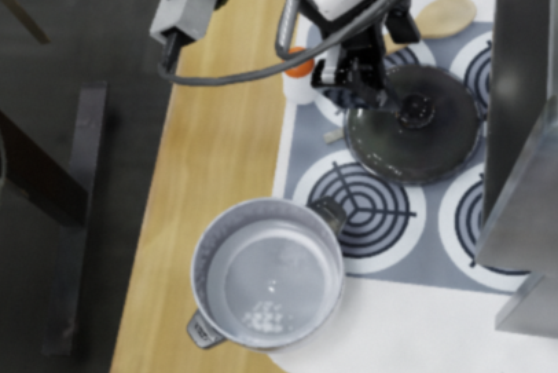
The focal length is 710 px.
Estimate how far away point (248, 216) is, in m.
0.616
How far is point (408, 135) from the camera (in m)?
0.622
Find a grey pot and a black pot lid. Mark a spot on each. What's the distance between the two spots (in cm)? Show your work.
Grey pot: at (282, 297), depth: about 61.6 cm
Black pot lid: at (436, 152), depth: about 61.4 cm
Gap in the image plane: about 18.3 cm
Depth gap = 61.6 - 61.4 = 0.2 cm
Distance = sqrt(gap in the image plane^2 + depth gap^2) = sqrt(18.3^2 + 0.2^2) = 18.3 cm
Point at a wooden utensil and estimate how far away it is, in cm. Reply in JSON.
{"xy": [450, 14], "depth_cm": 66.8}
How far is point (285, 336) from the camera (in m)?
0.605
